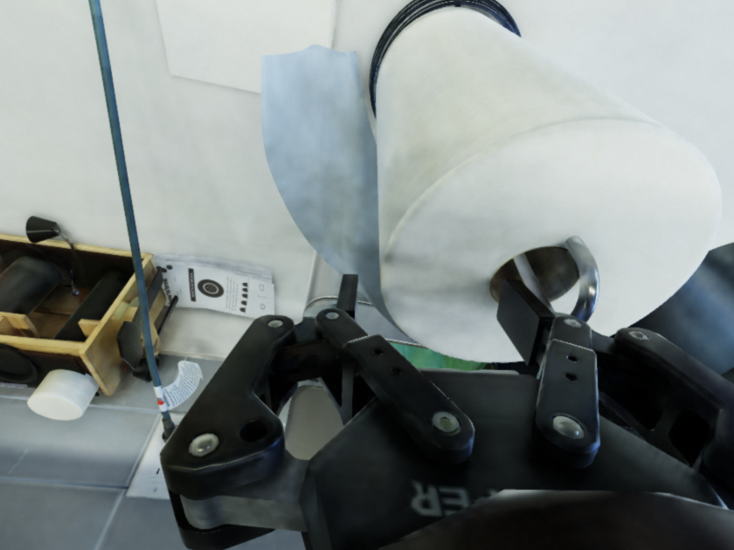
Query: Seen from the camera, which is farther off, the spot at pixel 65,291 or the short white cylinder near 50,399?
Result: the spot at pixel 65,291
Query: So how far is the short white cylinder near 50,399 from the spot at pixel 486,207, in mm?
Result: about 573 millimeters
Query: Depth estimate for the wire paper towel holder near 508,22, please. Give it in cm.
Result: about 33.4 centimeters
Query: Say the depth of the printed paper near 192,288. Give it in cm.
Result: about 62.1 centimeters
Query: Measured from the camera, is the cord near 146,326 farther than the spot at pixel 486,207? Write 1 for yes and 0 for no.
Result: 1
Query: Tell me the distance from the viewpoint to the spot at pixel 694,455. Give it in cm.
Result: about 9.5 centimeters
